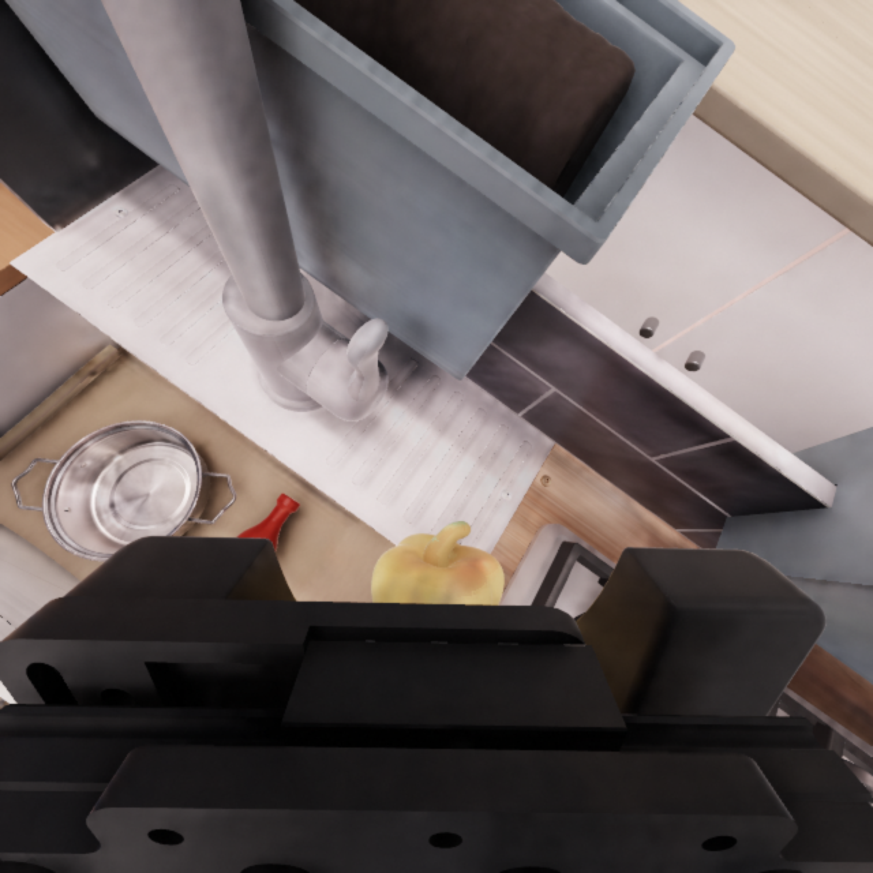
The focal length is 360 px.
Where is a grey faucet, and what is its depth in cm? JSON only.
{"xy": [356, 392], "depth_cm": 15.9}
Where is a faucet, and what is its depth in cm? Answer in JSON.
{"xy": [176, 48], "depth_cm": 6.6}
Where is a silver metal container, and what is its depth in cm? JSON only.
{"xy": [116, 504], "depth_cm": 26.8}
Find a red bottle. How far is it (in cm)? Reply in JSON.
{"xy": [287, 508], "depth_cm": 26.4}
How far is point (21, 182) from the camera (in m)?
0.19
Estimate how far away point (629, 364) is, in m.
0.15
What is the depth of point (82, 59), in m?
0.14
